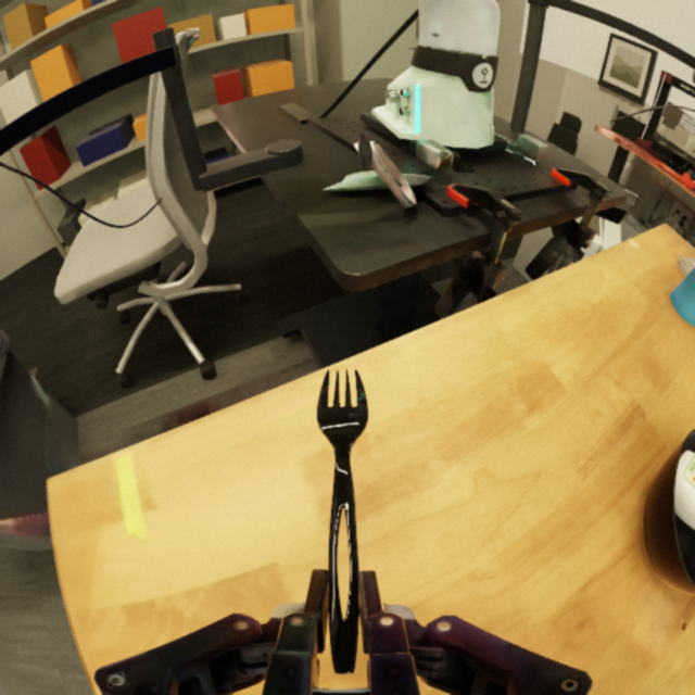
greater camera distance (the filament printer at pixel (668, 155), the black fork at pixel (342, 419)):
filament printer
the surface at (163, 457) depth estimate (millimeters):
275
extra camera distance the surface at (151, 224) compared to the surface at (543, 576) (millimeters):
665
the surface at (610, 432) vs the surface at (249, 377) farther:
surface at (249, 377)
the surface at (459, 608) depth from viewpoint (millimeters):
197
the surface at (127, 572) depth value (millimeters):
209
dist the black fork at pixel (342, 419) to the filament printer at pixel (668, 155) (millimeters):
1658
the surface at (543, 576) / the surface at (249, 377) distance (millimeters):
1114
